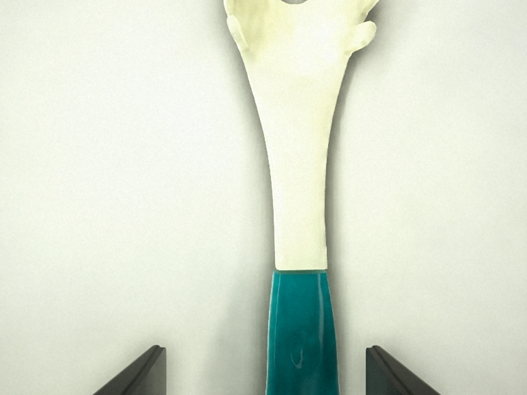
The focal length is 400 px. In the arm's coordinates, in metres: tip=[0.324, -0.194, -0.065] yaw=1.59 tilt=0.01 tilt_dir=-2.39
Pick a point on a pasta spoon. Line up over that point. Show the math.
Pasta spoon: at (283, 77)
Going straight down, the gripper lands at: (265, 344)
Offset right in the picture ≈ 0.004 m
Offset up in the picture ≈ 0.063 m
Picture right, in the arm's axes = (cos(yaw), sin(yaw)) = (cos(1.59), sin(1.59)) = (-0.019, 1.000)
Picture up, in the arm's axes = (-sin(yaw), cos(yaw)) = (-1.000, -0.019)
Move = offset right × picture right + offset up × picture up = 0.004 × (-0.019, 1.000) + 0.063 × (-1.000, -0.019) = (-0.063, 0.003) m
New position = tip + move = (0.324, -0.194) + (-0.063, 0.003) = (0.261, -0.191) m
Distance to move = √((-0.063)² + 0.003²) = 0.063 m
Already lined up (within 0.02 m)? 0.063 ≥ 0.02, so no
